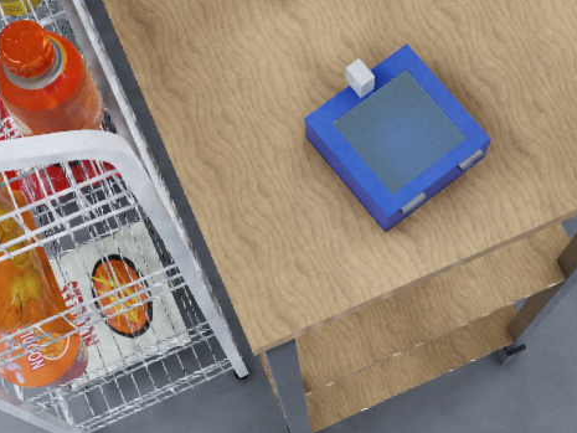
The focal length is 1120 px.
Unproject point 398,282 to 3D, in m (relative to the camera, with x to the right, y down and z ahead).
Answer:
(0.079, 0.047, 0.795)

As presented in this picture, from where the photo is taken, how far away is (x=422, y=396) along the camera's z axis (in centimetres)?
168.9

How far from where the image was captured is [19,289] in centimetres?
108.0

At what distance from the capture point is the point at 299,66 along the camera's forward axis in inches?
33.35

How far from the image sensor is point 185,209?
1792mm

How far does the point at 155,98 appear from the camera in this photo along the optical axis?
844 millimetres

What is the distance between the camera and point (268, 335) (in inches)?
31.01

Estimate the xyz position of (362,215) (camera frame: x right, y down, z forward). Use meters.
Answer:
(0.054, -0.001, 0.811)

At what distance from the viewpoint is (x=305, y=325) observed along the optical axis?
2.587ft

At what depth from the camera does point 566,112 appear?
82.8 cm

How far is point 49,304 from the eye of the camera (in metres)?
1.125
